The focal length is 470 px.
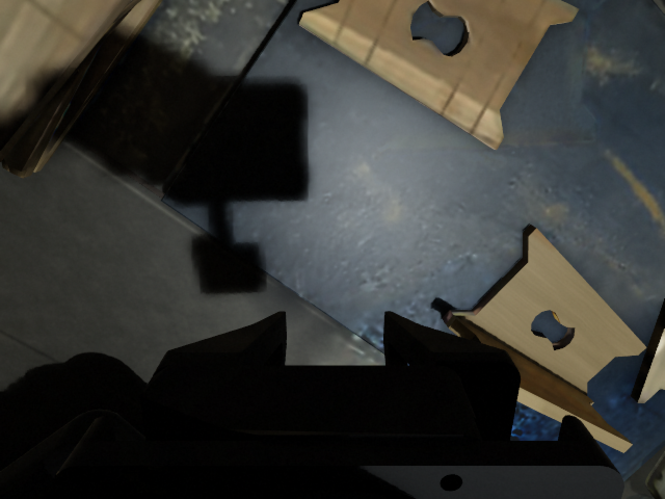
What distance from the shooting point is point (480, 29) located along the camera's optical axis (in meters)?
0.301

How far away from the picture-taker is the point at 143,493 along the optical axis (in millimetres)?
84

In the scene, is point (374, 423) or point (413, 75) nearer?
point (374, 423)

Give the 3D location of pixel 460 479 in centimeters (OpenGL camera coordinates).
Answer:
(2.3, -4.1, -8.4)

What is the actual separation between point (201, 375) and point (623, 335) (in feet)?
1.318

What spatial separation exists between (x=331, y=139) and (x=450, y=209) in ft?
0.342

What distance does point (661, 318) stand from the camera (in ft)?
1.306

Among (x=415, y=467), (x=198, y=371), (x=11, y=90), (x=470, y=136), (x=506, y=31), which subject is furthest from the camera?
(x=470, y=136)

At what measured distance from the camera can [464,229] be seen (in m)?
0.360

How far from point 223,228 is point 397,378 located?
0.263 m

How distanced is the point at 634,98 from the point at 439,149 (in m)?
0.144

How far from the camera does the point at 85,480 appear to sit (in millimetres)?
83

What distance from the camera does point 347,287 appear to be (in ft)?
1.210

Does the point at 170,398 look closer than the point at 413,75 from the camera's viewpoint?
Yes

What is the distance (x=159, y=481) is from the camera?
83mm

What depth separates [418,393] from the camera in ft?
0.322

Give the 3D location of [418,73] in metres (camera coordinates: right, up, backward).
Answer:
(0.057, 0.116, -0.308)
